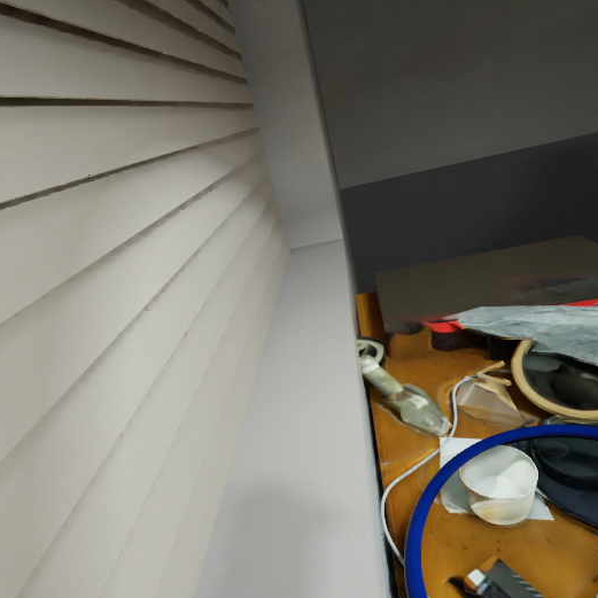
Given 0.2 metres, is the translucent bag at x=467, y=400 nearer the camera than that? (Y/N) N
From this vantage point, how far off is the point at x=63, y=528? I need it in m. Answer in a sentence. That's 0.201 metres.
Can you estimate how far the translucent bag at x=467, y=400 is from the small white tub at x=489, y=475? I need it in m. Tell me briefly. Close to 0.127 metres.
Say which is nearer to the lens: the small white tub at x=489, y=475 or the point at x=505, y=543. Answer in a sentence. The point at x=505, y=543 is in front.
